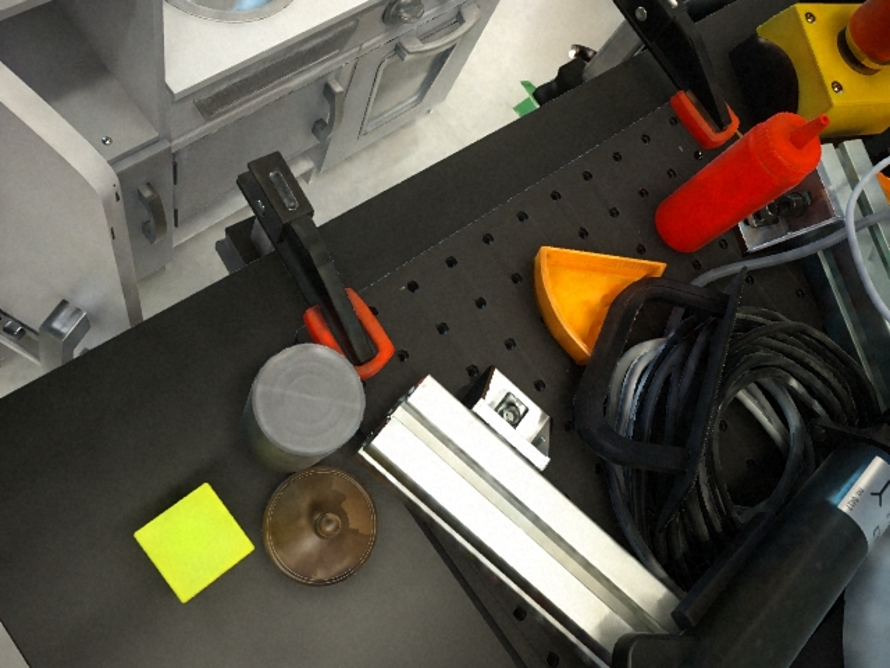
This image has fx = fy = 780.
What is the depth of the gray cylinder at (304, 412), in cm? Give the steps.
Physical size ≈ 4.2 cm
Opposite edges: (260, 368), (339, 447)
Apparent size = √((339 − 260)² + (447 − 368)²) = 112 px
Depth = focal length × physical size ÷ apparent size = 780 × 4.2 ÷ 112 = 29.2 cm
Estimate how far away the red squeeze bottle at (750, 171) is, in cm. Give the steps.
Physical size ≈ 10.8 cm
Opposite edges: (658, 232), (829, 120)
Apparent size = √((829 − 658)² + (232 − 120)²) = 204 px
Depth = focal length × physical size ÷ apparent size = 780 × 10.8 ÷ 204 = 41.3 cm
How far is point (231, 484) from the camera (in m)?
0.340
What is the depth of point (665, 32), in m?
0.453
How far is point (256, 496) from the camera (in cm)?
34.2
